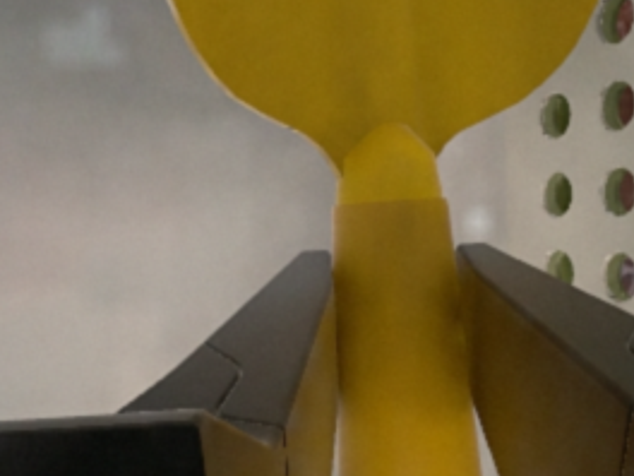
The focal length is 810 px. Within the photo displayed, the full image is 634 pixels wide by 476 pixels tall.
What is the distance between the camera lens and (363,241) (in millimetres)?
100

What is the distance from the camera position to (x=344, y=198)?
103 mm

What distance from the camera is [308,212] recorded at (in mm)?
154

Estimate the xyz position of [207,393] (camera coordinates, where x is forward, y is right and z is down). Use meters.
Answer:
(0.067, -0.009, 0.013)

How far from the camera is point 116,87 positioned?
0.461 ft

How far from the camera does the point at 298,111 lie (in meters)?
0.10

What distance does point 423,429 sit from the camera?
9.8 centimetres

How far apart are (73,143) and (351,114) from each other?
57 mm

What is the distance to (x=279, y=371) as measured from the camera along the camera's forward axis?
0.231 ft

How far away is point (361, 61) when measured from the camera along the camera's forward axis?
0.340 ft

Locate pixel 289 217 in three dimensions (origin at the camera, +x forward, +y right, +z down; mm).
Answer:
(153, -5, -4)

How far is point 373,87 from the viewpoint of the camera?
0.10 meters

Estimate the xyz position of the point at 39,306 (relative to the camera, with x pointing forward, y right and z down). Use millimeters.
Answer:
(137, -45, 11)
